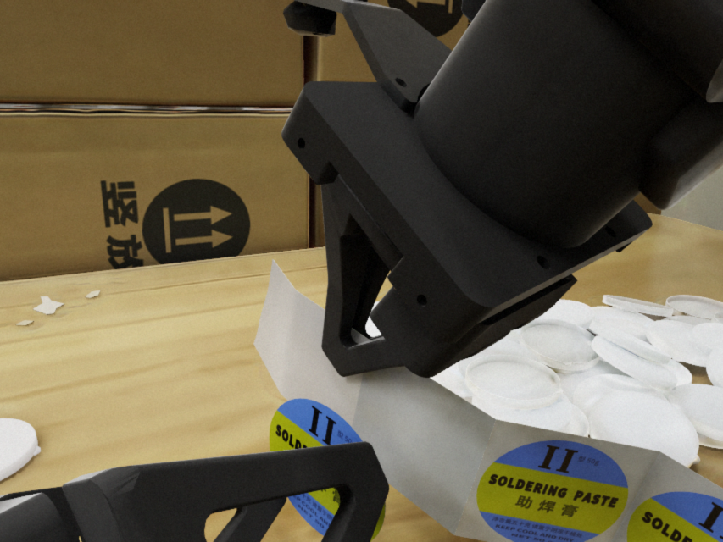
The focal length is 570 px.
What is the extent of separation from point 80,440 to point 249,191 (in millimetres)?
369

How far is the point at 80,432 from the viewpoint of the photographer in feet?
1.037

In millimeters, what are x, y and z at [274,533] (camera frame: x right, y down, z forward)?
(-38, 115, 250)

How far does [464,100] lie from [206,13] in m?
0.515

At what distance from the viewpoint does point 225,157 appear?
23.86 inches

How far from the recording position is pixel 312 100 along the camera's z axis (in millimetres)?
124

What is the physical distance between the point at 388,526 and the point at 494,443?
0.104 meters

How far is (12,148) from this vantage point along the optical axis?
0.516 meters

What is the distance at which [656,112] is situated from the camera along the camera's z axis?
0.352 ft

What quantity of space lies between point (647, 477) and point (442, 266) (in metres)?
0.120

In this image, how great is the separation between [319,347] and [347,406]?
25 mm

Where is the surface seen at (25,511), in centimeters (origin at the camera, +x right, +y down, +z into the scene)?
(-5.9, 4.2, 10.0)

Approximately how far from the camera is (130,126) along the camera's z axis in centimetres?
55.5

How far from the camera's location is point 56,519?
0.332 feet

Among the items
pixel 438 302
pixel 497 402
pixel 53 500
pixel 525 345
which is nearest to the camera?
pixel 438 302

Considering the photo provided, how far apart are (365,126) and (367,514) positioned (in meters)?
0.095

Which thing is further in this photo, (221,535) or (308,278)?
(308,278)

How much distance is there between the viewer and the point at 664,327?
16.72 inches

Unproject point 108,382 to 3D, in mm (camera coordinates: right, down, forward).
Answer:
(-162, 72, 367)

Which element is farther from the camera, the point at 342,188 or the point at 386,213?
the point at 342,188

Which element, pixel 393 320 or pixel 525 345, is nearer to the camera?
pixel 393 320

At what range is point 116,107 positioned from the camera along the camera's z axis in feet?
1.875

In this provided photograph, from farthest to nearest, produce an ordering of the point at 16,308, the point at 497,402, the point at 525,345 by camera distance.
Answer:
1. the point at 16,308
2. the point at 525,345
3. the point at 497,402
